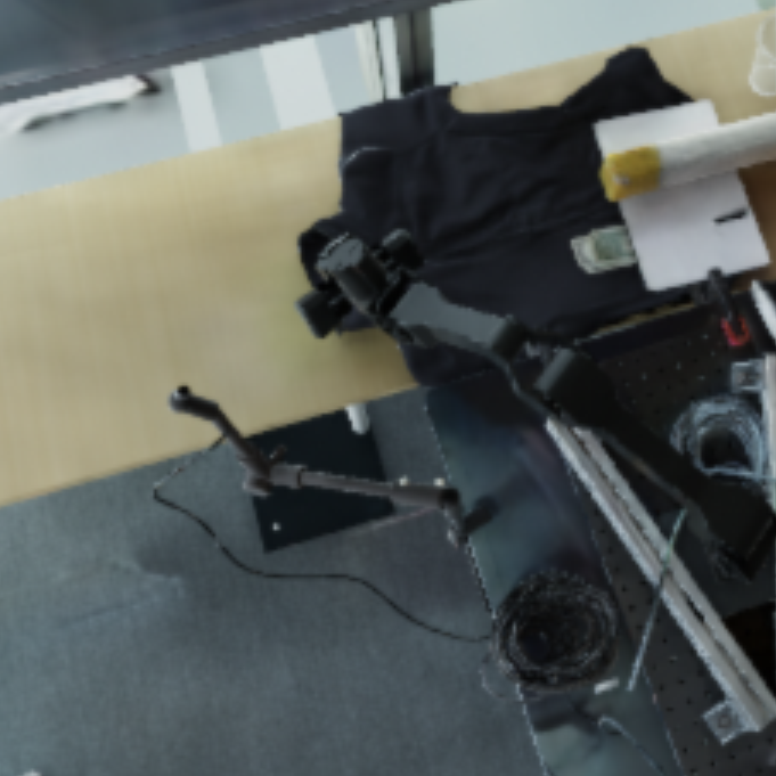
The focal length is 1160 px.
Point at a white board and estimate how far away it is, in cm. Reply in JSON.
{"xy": [681, 213], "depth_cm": 180.6}
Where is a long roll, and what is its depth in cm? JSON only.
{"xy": [719, 152], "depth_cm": 178.6}
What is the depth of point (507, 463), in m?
1.54
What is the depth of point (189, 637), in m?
2.23
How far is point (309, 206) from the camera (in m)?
1.80
